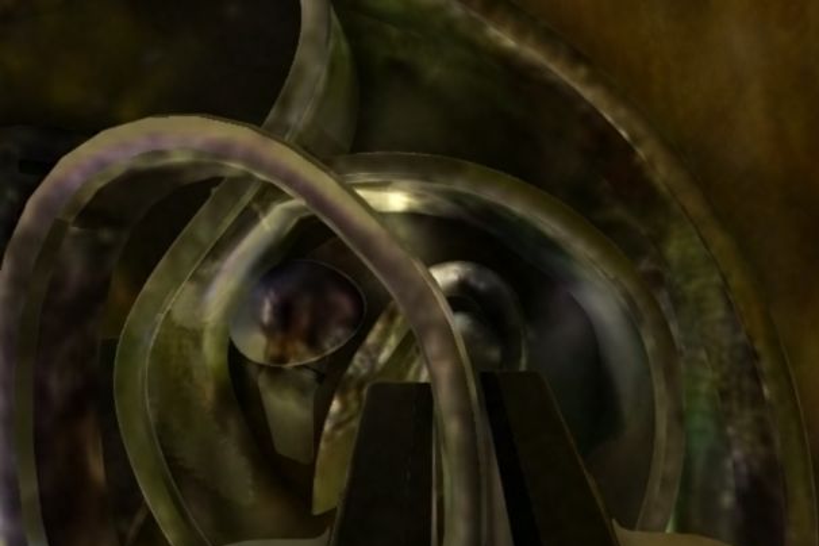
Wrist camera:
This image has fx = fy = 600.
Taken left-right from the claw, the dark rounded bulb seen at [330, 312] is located 2.7 centimetres to the left.
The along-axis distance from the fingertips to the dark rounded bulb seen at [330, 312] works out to 6.7 centimetres.
